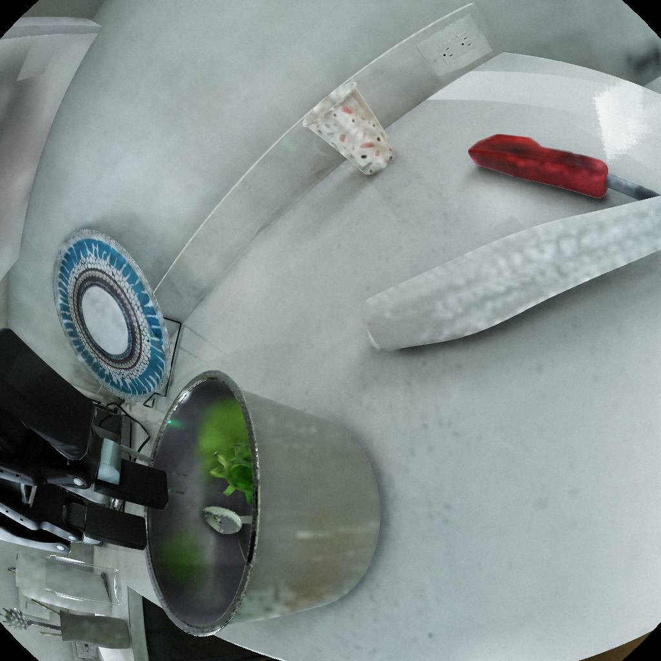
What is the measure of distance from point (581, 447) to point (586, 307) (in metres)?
0.082

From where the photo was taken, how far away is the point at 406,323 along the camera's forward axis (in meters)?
0.188

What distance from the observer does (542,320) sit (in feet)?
0.513

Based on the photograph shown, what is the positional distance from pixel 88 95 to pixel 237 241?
42.0cm

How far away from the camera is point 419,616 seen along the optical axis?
0.119 meters

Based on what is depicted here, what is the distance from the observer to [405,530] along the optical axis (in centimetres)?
15.7

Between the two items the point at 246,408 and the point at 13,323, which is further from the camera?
the point at 13,323

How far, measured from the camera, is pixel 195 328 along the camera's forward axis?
0.599 metres

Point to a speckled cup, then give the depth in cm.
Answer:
(358, 141), 32.6 cm

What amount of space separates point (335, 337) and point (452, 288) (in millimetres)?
138

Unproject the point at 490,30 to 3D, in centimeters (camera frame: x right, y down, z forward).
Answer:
(26.3, -49.1, 27.0)

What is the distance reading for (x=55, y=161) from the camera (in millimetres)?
349

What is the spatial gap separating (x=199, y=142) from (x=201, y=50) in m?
0.167

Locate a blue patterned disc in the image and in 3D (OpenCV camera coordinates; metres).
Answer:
(89,261), at (-0.518, -0.148, 0.498)

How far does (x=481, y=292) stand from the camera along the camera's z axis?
0.153m

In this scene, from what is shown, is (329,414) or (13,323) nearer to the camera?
(329,414)

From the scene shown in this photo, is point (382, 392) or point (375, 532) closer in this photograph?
point (375, 532)

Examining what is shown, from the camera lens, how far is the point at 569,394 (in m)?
0.129

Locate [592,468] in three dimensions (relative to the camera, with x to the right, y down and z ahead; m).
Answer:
(0.133, 0.070, 0.102)
